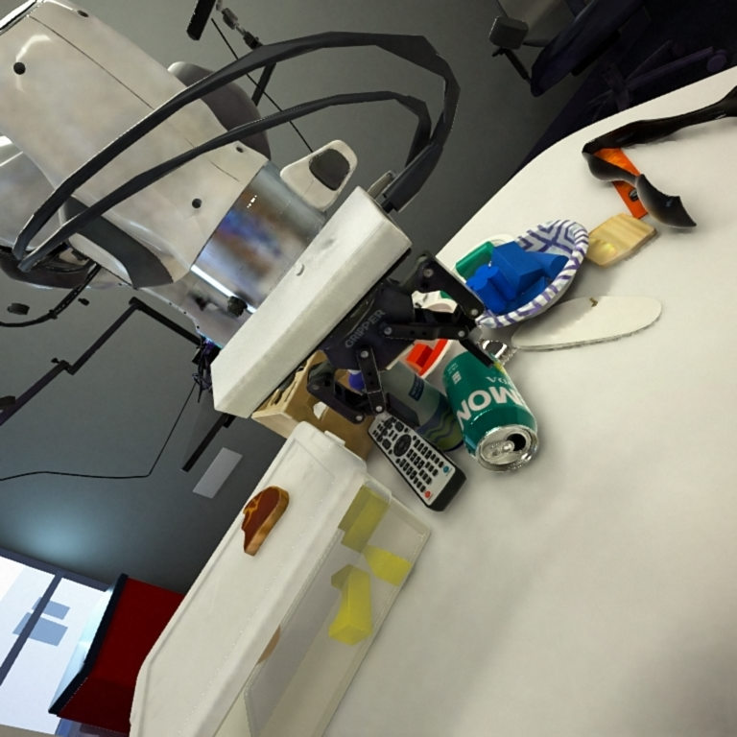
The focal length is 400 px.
Guess how far the remote control at [443, 485] is from the lens. Use meters. No need to be exact. Leave out the unit. 0.39
At what distance from the camera does the chair at [567, 59] appear? Use meters. No need to be exact. Leave out the unit. 1.65
Which object, the spot at [610, 351] or the spot at [696, 705], has more distance to the camera? spot at [610, 351]
How far away from the viewer does the spot at [207, 242] sit? Use meters. No need to be exact. Leave out the unit. 0.23
Could you estimate how far the green can at [479, 398] is from the camera? Use meters. No need to be exact. Leave out the unit. 0.36
